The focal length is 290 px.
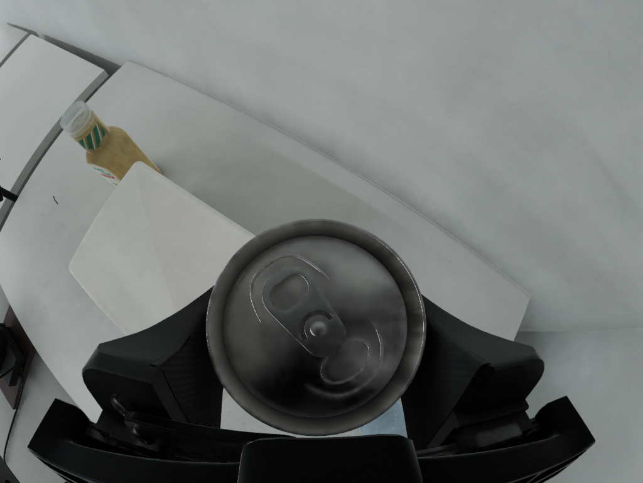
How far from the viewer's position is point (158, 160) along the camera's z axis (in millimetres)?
426

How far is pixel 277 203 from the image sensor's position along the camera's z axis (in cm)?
41.7

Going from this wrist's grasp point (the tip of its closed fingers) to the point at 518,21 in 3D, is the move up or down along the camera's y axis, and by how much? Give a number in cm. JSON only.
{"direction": "up", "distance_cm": 17.1}

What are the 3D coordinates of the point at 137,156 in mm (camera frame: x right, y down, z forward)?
(-260, -119, 337)

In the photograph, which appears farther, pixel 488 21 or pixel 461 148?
pixel 461 148

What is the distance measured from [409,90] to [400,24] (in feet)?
0.23

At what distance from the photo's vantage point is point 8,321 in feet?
1.13

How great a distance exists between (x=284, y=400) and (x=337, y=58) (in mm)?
293

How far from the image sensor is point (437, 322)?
0.08 metres

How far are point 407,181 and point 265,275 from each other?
1.116 feet

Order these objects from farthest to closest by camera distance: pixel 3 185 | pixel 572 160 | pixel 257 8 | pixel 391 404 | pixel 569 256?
pixel 3 185
pixel 569 256
pixel 257 8
pixel 572 160
pixel 391 404

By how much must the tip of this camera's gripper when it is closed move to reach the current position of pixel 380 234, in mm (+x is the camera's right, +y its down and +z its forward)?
(90, -35, 297)

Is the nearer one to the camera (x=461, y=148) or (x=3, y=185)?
(x=461, y=148)

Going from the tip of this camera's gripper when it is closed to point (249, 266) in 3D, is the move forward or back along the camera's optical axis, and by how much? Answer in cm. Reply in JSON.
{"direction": "back", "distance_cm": 4.6}

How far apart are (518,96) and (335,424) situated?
0.25 meters

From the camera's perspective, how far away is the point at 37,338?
1.080ft

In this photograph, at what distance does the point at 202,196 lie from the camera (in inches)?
16.28

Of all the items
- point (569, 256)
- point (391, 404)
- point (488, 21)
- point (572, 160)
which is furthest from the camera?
point (569, 256)

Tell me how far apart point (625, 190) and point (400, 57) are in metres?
0.24

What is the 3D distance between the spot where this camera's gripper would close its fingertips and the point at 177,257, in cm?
18.3

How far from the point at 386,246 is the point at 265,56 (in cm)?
33.5

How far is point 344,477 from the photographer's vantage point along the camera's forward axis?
0.02 meters

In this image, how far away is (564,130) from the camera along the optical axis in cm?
16.1

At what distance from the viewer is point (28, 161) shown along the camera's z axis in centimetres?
41.7

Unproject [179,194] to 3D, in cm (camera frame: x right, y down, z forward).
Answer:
(-14.2, -4.7, 26.1)

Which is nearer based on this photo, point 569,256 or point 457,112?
point 457,112

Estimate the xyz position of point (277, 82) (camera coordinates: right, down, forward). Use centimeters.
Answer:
(-5.9, -21.0, 33.8)
